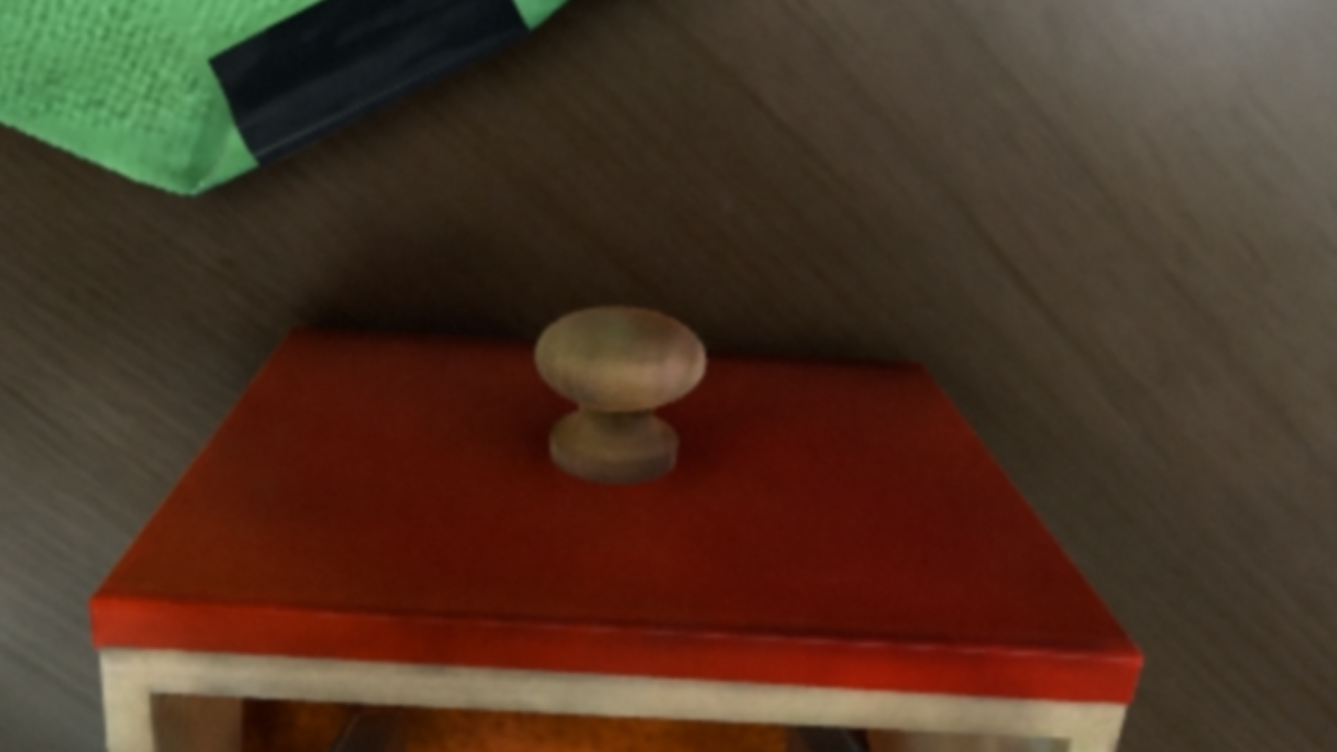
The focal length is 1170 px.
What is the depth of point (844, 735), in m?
0.149
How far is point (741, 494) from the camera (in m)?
0.156
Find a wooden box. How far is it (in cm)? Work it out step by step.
Pixel: (342, 539)
Endpoints: (97, 589), (1095, 592)
Size in pixels = sqrt((1095 - 97)**2 + (592 - 589)**2) = 998 px
Actual size ~ 11.3 cm
Distance = focal length * actual size / size in pixels = 1170 * 11.3 / 998 = 13.2 cm
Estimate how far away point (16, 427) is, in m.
0.217
